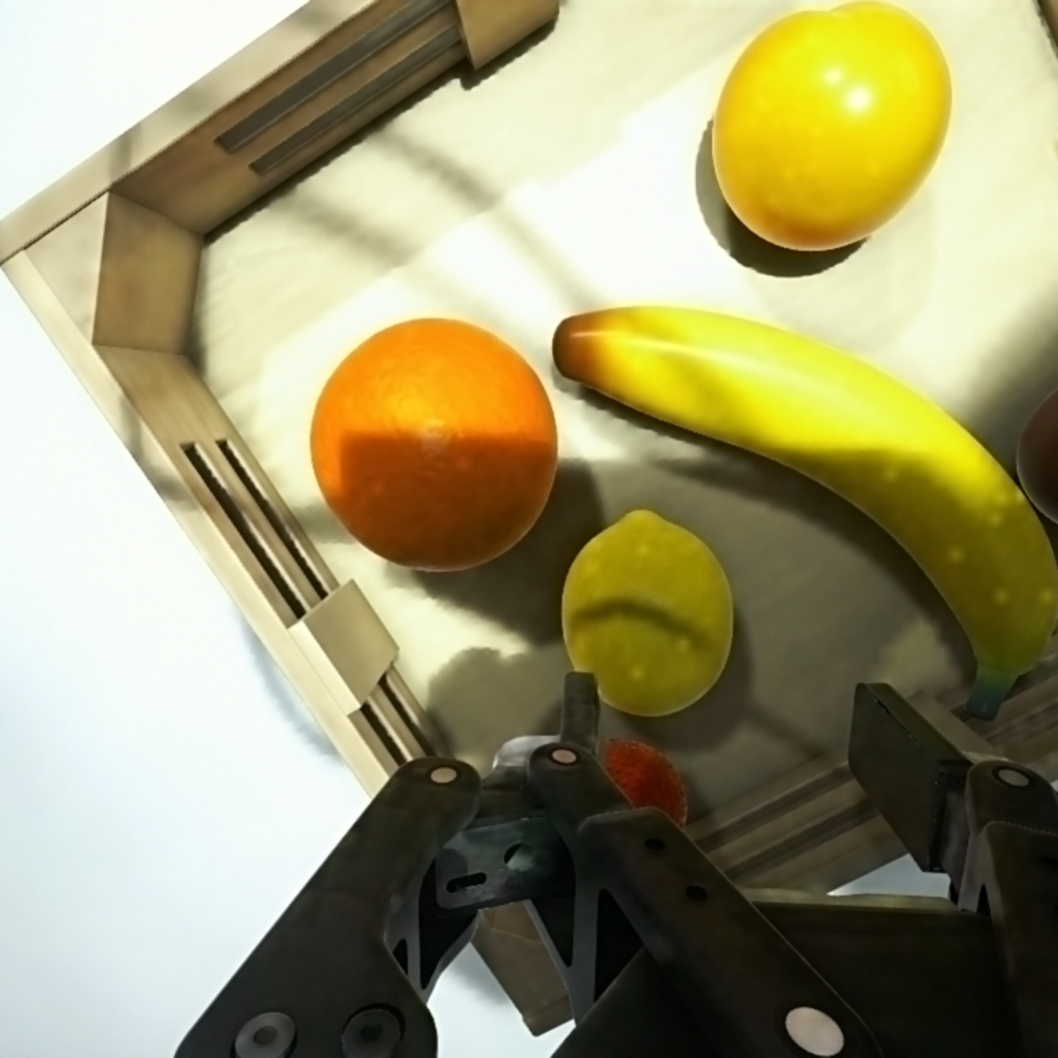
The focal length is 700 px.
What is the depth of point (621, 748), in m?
0.236
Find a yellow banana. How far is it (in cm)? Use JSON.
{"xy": [838, 408], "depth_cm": 19.7}
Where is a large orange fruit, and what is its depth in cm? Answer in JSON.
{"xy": [396, 430], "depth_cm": 17.0}
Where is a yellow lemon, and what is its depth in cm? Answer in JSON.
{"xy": [679, 601], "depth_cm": 19.4}
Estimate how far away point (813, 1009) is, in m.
0.064
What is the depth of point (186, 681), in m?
0.260
